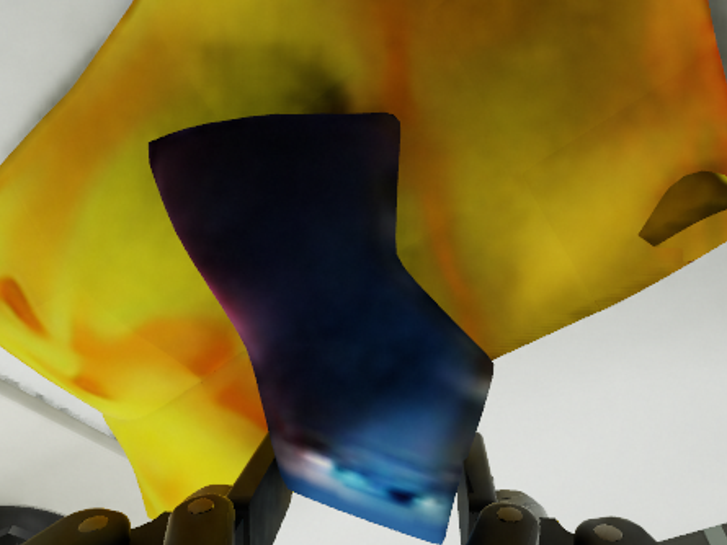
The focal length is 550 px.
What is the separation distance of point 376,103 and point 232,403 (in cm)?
9.3

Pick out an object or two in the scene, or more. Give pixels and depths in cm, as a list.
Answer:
- blue scrap (288, 283): 11.0 cm

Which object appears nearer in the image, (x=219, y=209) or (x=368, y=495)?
(x=219, y=209)

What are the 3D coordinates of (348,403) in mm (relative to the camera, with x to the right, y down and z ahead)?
(-2, 28, 119)

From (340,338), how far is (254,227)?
0.029 m

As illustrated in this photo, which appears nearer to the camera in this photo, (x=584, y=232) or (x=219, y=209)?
(x=219, y=209)

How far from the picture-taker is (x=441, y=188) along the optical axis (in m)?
0.133

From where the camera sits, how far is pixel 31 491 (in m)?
0.279

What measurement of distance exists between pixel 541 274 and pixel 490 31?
62 millimetres

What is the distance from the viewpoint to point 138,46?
0.404 feet

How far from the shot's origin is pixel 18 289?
0.152 meters

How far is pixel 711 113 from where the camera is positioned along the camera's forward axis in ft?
0.416

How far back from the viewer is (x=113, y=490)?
280 mm

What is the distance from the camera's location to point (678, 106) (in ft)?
0.412

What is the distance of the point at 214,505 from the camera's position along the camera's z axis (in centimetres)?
11.9

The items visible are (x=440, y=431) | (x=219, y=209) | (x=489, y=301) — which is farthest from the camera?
(x=489, y=301)

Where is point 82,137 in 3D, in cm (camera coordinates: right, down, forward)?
(-6.2, -3.1, 12.9)

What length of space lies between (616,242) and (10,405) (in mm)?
231
